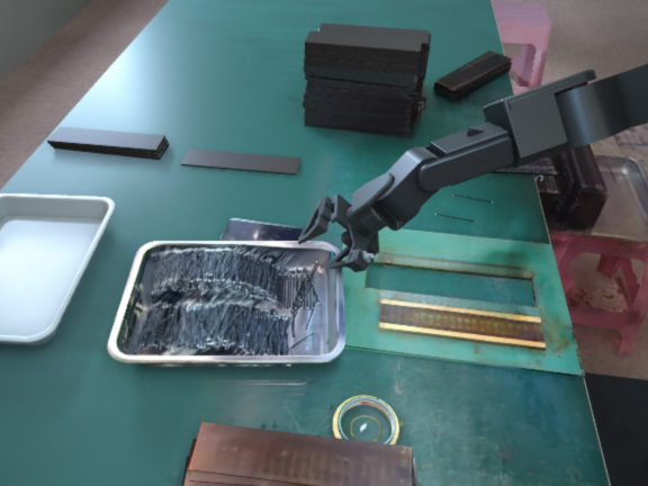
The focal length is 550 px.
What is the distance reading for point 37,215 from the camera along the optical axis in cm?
111.9

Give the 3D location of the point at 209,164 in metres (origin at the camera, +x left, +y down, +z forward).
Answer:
(0.262, -0.180, 1.261)

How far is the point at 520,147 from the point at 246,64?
1039mm

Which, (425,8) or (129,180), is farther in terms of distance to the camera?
(425,8)

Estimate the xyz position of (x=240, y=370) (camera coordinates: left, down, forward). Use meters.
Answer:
(0.133, 0.202, 0.871)

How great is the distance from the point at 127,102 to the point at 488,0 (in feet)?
4.437

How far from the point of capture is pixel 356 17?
1.905 metres

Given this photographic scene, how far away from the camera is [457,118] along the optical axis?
143.0cm

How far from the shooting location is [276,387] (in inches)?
33.48

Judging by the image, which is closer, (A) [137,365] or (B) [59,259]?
(A) [137,365]

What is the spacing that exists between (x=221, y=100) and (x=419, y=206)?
2.713ft

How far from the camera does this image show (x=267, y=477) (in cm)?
66.3

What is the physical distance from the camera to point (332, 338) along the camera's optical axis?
89.5cm

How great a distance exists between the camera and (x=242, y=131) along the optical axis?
137.6cm

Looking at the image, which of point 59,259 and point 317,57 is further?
point 317,57

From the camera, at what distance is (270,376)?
0.865m

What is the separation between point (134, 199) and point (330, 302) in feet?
1.673
